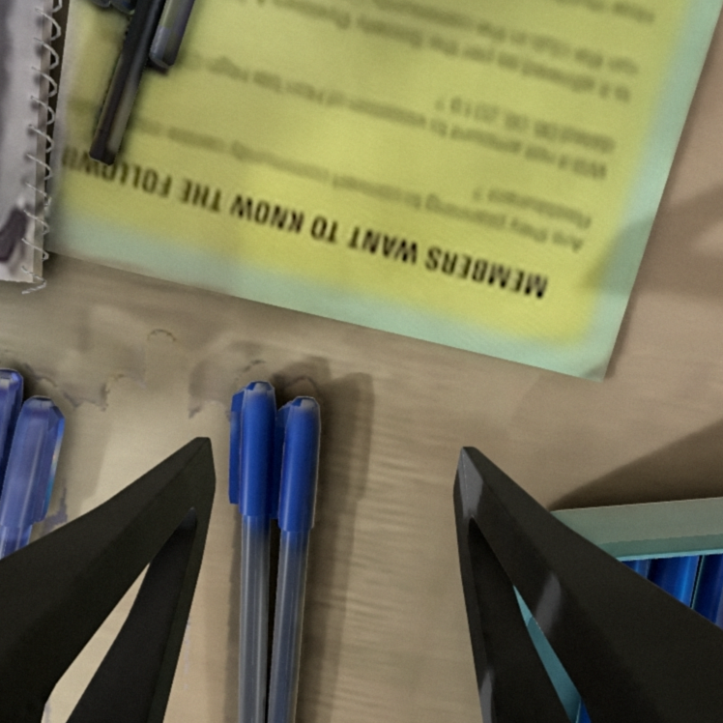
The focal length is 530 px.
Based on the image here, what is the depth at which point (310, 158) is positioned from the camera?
0.165 m

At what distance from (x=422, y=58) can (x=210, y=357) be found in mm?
115

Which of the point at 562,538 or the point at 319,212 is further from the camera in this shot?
the point at 319,212

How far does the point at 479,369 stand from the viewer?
17.1 cm

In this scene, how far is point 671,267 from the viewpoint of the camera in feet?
0.547

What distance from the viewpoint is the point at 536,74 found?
161 millimetres

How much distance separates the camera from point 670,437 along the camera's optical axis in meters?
0.171

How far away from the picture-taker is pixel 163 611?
0.303 feet

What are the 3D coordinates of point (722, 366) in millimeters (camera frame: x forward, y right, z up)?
(169, 115, -2)

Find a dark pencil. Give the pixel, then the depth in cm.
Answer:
(154, 5), 15.6 cm

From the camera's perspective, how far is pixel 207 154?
0.543 feet

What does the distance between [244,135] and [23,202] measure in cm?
7.0

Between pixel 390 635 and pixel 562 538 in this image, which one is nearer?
pixel 562 538

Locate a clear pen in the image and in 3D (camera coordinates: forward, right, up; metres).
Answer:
[285,620], at (0.168, -0.024, -0.083)

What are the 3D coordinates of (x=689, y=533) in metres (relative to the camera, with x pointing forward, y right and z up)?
(0.133, 0.082, -0.043)

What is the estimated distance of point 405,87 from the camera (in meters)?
0.162

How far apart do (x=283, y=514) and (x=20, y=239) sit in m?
0.117

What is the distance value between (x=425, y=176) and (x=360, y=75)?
1.45 inches
